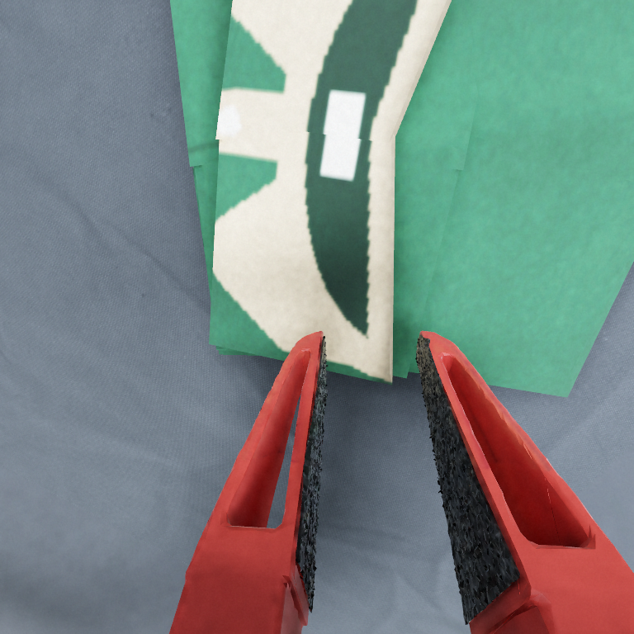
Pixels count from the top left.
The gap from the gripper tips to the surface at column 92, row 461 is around 22.9 centimetres.
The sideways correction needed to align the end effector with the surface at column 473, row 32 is 2.8 centimetres right.
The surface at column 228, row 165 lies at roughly 11.2 centimetres from the camera.
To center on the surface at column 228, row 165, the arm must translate left.
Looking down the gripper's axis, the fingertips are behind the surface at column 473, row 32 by 6.0 centimetres.
